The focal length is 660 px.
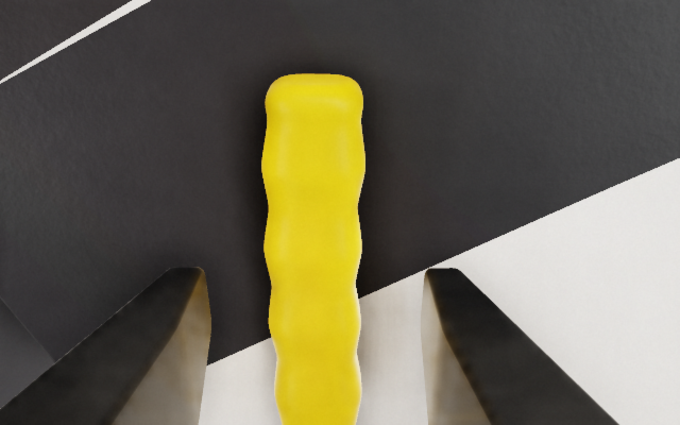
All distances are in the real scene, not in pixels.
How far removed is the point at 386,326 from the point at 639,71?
0.05m

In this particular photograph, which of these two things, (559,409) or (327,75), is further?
(327,75)

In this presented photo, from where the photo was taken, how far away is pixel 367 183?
0.09m

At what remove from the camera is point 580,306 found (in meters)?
0.10

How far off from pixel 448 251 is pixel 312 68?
0.03 metres

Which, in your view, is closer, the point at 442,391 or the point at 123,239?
the point at 442,391

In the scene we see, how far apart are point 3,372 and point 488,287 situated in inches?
41.77

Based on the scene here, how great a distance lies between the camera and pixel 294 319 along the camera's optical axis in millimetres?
86

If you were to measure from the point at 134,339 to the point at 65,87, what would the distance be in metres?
0.04

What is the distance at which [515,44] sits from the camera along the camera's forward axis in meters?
0.09

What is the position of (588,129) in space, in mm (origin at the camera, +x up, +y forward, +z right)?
(11, 89, 34)

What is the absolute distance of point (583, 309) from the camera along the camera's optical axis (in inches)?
3.94

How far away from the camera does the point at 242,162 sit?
0.298 ft

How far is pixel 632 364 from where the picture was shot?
0.341 feet

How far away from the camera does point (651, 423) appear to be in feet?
0.36

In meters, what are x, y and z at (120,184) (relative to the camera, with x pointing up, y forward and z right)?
(0.004, 0.092, -0.031)

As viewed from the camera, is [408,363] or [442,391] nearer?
[442,391]

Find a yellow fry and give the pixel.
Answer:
(318,307)
